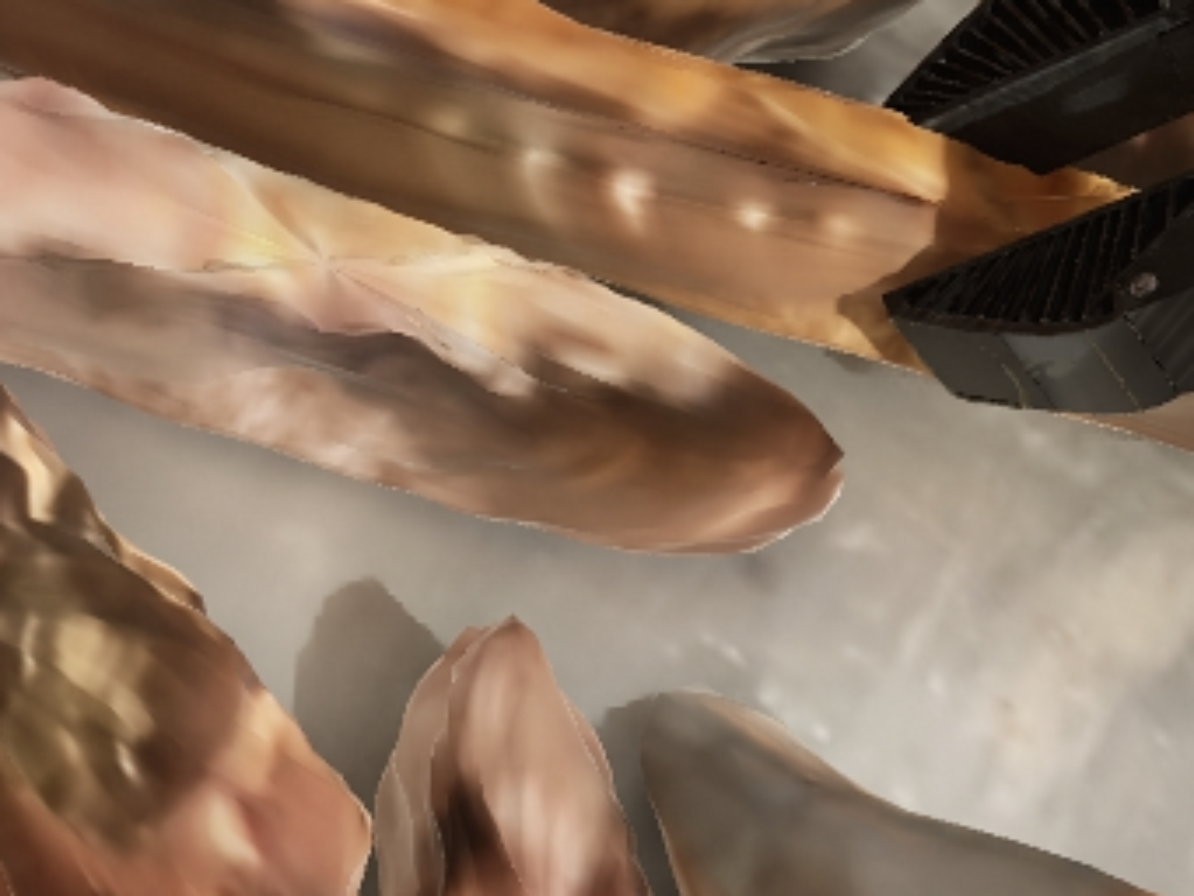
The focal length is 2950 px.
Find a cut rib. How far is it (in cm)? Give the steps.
Location: (639, 421)
Opposite edges: (246, 440), (332, 193)
Size in pixels = sqrt((332 - 246)**2 + (440 - 193)**2) = 262 px
Real size ~ 4.1 cm
Depth = focal length * real size / size in pixels = 2950 * 4.1 / 262 = 46.2 cm
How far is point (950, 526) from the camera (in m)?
0.532
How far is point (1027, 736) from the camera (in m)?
0.511
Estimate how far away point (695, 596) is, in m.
0.490
